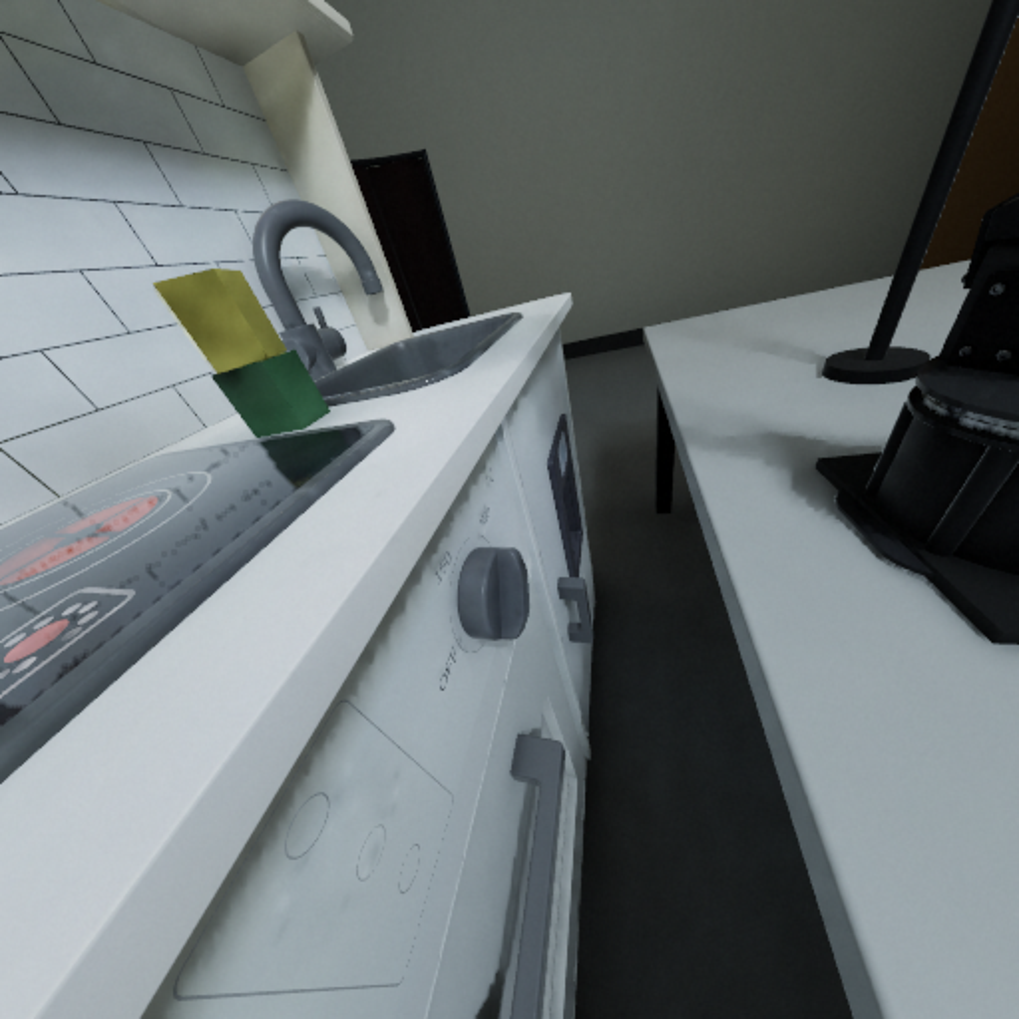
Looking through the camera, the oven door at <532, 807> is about 25.1 cm away.
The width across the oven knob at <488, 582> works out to 2.9 cm.
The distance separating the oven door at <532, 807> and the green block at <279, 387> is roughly 33.0 cm.
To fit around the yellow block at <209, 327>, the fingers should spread 3.9 cm.
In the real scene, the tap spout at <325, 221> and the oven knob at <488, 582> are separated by 40.5 cm, point to point.
